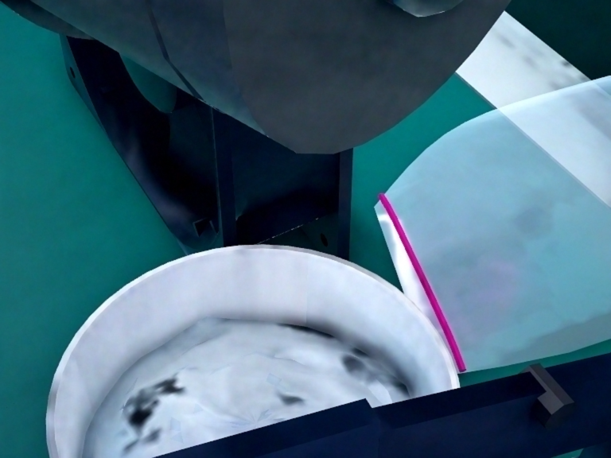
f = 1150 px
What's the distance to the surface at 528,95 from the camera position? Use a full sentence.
The camera sees the surface at 528,95 at a depth of 0.387 metres.
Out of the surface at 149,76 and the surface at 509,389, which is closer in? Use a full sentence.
Comparing how far the surface at 149,76 and the surface at 509,389 are from the camera, the nearer is the surface at 509,389.
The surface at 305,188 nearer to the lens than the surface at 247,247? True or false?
false
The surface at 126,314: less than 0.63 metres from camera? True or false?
true
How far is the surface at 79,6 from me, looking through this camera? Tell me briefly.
The surface at 79,6 sits 0.113 metres from the camera.
